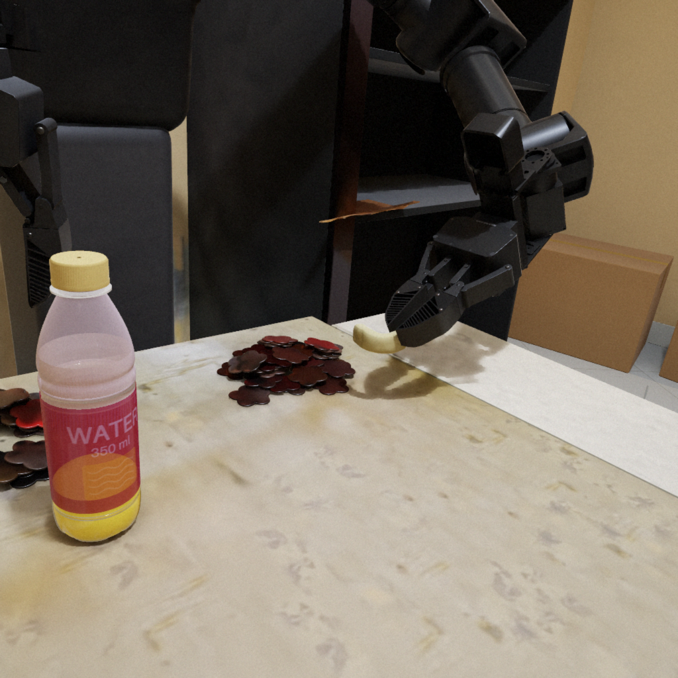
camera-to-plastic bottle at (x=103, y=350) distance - 13 inches
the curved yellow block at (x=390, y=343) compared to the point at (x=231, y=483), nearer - The point at (x=231, y=483)
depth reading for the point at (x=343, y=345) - 28 inches
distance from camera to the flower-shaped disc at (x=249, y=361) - 24 inches
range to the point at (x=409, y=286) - 23 inches
